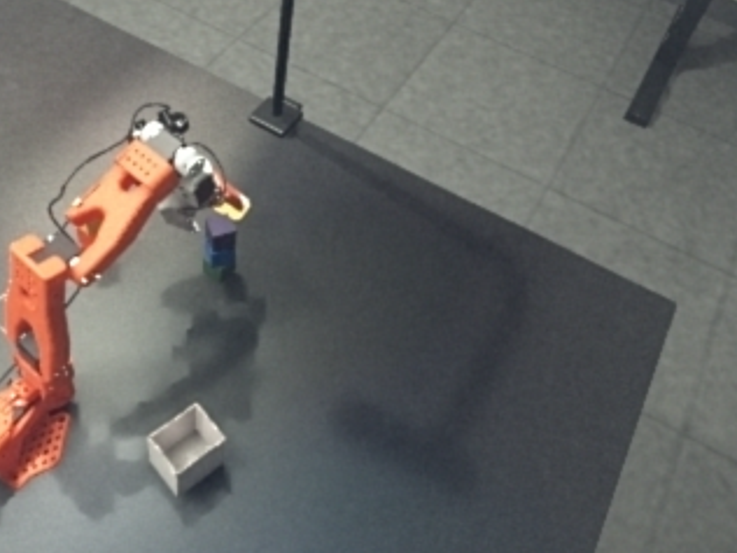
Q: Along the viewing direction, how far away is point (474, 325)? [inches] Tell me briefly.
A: Close to 38.7 inches.
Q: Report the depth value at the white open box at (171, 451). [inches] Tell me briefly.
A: 32.6 inches from the camera.
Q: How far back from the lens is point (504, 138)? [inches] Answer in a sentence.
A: I'd say 88.9 inches.
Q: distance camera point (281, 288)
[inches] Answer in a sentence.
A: It's roughly 38.1 inches from the lens.
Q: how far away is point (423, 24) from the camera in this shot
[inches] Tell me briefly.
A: 98.7 inches from the camera.
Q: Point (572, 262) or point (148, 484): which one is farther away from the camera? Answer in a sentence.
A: That's point (572, 262).
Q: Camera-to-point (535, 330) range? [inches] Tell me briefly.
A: Looks like 39.2 inches.
